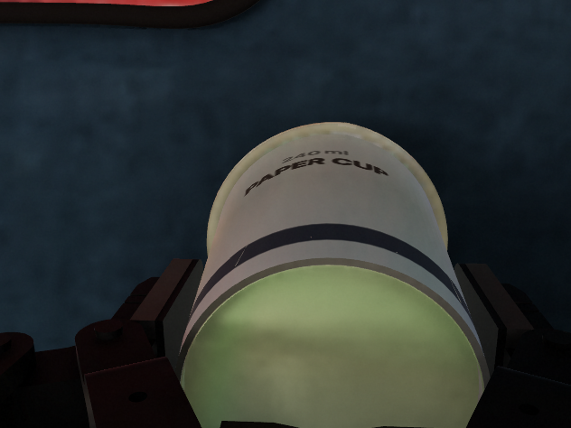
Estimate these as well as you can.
what is distance between the spot at (441, 329) and the spot at (319, 343)
In centimeters, please.

About 2.2 cm.

How far is the spot at (99, 9) from where the picture was taken in centimeters?

About 20.5 cm.

Say which is nearer to the lens: the spot at (345, 183) or the spot at (258, 333).

The spot at (258, 333).

